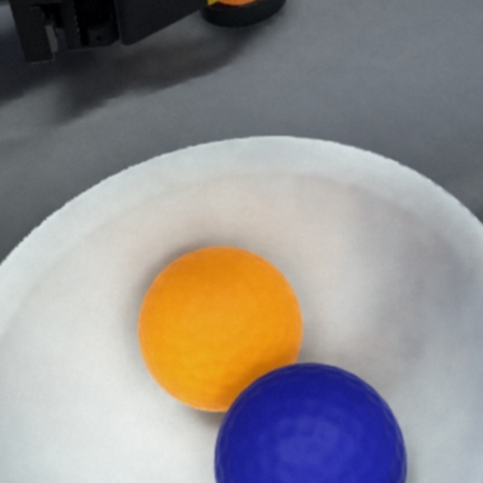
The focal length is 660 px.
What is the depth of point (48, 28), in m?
0.235
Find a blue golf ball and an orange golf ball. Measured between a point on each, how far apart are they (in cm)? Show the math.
Blue golf ball: at (328, 425), depth ≈ 11.9 cm
Orange golf ball: at (184, 318), depth ≈ 13.9 cm
Difference in the image plane ≈ 3.3 cm
Depth difference = 13.9 - 11.9 = 2.0 cm
Total distance = √(difference in the image plane² + depth difference²) = √(3.3² + 2.0²) = 3.9 cm
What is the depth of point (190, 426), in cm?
16.5
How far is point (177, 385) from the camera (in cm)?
14.4
